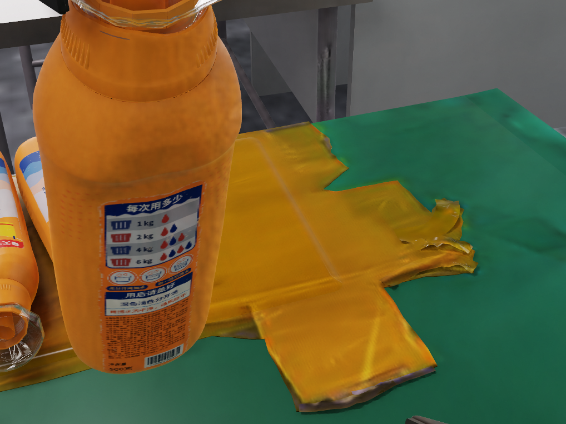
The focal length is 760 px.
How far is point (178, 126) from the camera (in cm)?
27.0
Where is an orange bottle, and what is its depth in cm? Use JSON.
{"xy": [119, 127], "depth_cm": 26.4}
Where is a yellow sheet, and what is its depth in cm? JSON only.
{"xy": [336, 322], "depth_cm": 67.1}
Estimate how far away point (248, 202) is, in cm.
83.0
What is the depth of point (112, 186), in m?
0.29
